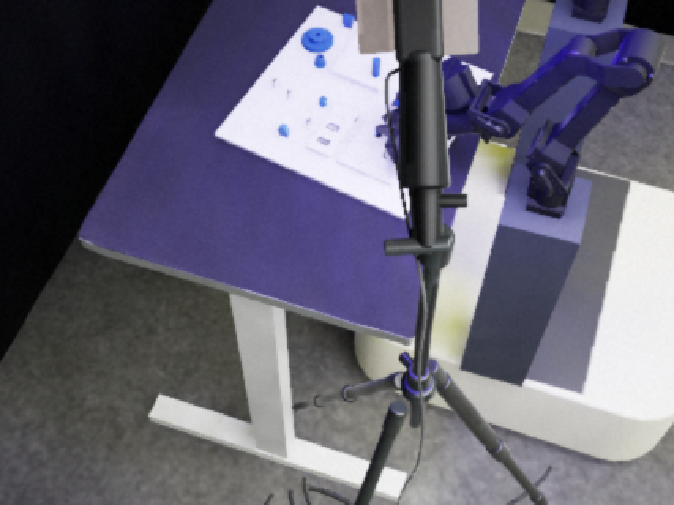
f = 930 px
camera to the surface at column 56, row 272 longer than camera to the light stand seen at column 420, row 59? Return JSON.
=> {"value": true}
Work out whether the surface at column 226, row 78 or the surface at column 67, row 171 is the more distant one. Return JSON.
=> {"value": "surface at column 67, row 171"}
Is the surface at column 357, row 461 less than 11 ft away from where the picture was taken? Return JSON.
=> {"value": true}
Say the depth of the surface at column 73, row 8. Measure in feet. Return JSON.
=> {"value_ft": 7.3}
Tell me how far into the scene the surface at column 548, row 262 sits, measured from the camera. Measure in feet. Return JSON.
=> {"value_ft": 5.4}
camera to the surface at column 166, row 86 distance pls
Measure in feet. Return JSON.
=> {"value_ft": 5.8}
